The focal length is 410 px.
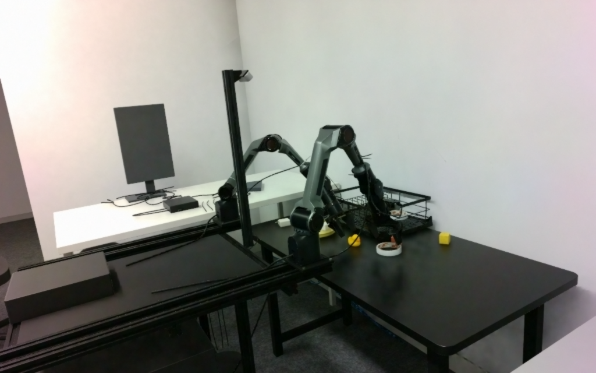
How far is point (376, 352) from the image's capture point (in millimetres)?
2009

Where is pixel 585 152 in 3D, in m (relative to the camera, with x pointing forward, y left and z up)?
(1.224, -0.860, 0.100)

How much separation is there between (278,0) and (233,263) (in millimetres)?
1825

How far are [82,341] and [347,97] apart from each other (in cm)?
162.4

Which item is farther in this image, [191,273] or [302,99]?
[302,99]

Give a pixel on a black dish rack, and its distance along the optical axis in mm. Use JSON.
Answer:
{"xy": [417, 224], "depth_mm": 1764}

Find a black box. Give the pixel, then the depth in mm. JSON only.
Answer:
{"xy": [176, 204], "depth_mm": 2003}

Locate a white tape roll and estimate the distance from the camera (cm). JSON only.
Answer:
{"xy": [394, 245], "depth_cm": 155.0}

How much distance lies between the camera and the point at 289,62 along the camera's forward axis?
2558 mm

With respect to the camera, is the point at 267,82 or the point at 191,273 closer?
the point at 191,273

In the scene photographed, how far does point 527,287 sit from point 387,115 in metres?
0.977

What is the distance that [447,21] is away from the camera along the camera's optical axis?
60.39 inches

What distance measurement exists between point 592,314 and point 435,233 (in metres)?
0.565

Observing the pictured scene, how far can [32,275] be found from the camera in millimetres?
1237

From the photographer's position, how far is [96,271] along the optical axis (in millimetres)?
1223

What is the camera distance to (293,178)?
8.387 ft

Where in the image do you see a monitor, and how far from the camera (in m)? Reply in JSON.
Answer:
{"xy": [137, 155], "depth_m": 2.330}

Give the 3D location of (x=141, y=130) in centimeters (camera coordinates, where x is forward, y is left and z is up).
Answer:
(232.1, 88.6, 31.5)

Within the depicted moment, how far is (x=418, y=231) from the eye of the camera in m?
1.702

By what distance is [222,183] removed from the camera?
8.424 ft

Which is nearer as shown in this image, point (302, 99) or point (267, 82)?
point (302, 99)
